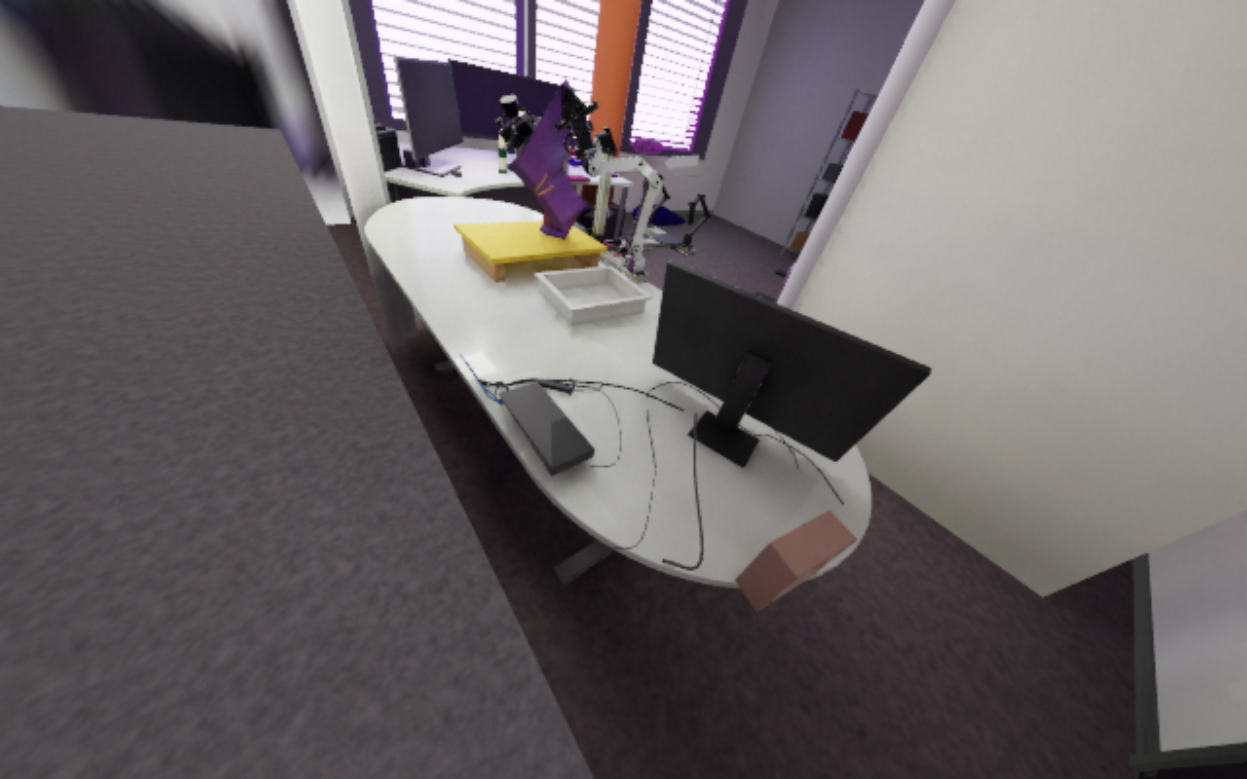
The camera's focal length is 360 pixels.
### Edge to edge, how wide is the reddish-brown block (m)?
About 0.08 meters, judging by the image.

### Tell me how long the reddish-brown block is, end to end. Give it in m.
Around 0.21 meters, longest side.

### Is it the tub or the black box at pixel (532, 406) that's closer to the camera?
That would be the black box.

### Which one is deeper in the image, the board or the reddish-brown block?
The board is further.

